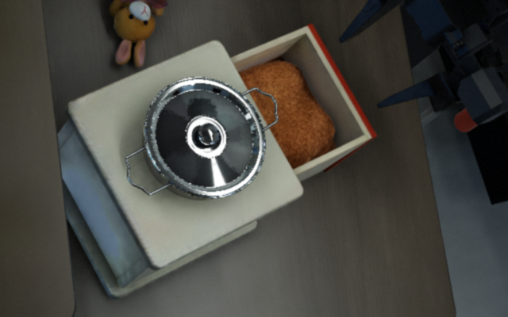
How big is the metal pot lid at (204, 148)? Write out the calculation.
True size ≈ 9.8 cm
Edge pixels: (204, 78), (204, 197)
Size in the image = 197 - 78 = 119 px
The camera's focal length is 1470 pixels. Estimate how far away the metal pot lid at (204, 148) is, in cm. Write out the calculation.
Depth = focal length * true size / size in the image = 1470 * 9.8 / 119 = 121.1 cm
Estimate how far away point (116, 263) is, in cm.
121.2
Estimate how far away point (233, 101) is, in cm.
116.8
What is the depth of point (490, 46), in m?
1.42
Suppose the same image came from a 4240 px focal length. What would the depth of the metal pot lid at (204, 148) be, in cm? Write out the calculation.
Depth = focal length * true size / size in the image = 4240 * 9.8 / 119 = 349.2 cm
